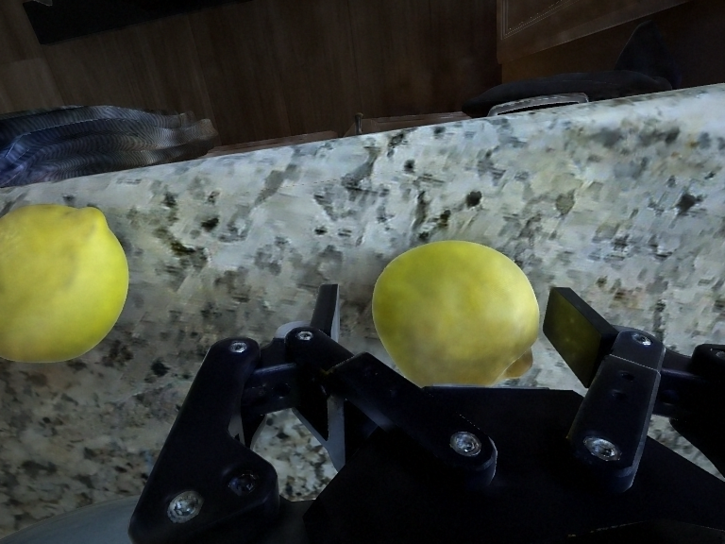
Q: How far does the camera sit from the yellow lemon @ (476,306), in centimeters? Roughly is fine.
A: It's 13 centimeters away.
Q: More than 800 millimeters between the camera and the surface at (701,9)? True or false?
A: false
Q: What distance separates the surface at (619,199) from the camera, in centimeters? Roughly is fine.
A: 17 centimeters from the camera.
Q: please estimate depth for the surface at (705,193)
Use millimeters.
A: 169 millimeters from the camera.
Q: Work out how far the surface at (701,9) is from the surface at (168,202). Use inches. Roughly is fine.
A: Somewhere around 19 inches.
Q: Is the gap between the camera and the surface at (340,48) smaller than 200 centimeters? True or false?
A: true
